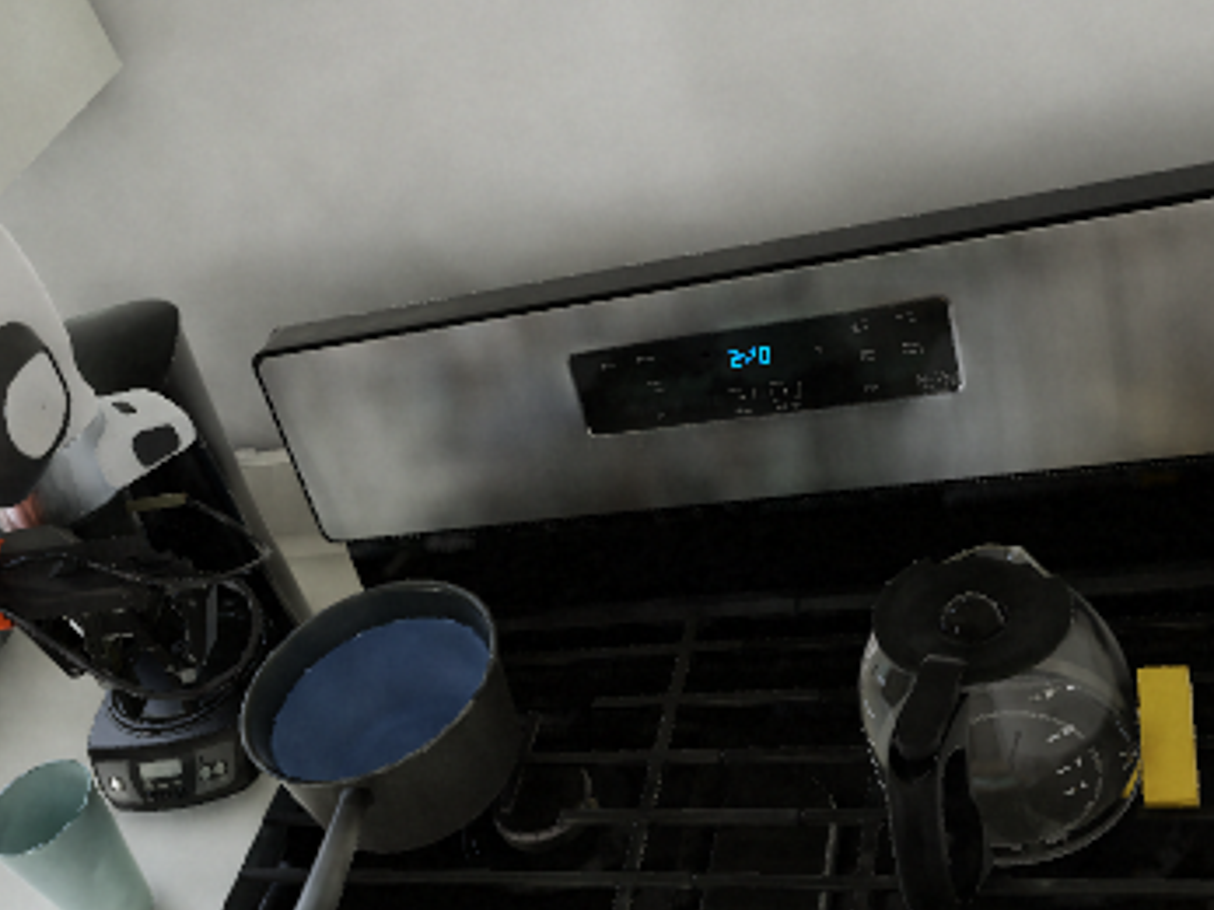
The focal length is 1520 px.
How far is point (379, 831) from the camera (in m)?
1.023
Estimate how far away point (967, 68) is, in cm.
96.2
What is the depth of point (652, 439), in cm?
106.2
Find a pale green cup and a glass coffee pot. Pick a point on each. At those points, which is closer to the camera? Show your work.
Pale green cup: at (89, 887), depth ≈ 108.9 cm
Glass coffee pot: at (1033, 799), depth ≈ 81.7 cm
Depths: 81.7 < 108.9
Answer: glass coffee pot
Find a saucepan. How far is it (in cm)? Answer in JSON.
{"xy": [386, 806], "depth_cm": 100.1}
